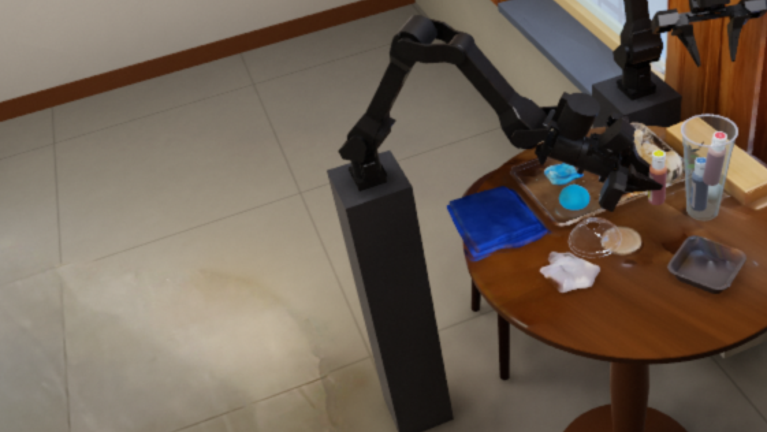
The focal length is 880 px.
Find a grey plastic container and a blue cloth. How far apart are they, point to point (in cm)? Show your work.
Grey plastic container: pixel (703, 274), depth: about 147.6 cm
Blue cloth: pixel (476, 220), depth: about 162.8 cm
Gap across the image: about 38.2 cm
Depth gap = 162.8 - 147.6 = 15.2 cm
Total distance = sqrt(gap across the image^2 + depth gap^2) = sqrt(38.2^2 + 15.2^2) = 41.1 cm
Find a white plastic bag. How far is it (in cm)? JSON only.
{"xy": [572, 276], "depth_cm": 149.1}
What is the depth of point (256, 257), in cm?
279.2
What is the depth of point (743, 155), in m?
1.665
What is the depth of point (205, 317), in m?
2.608
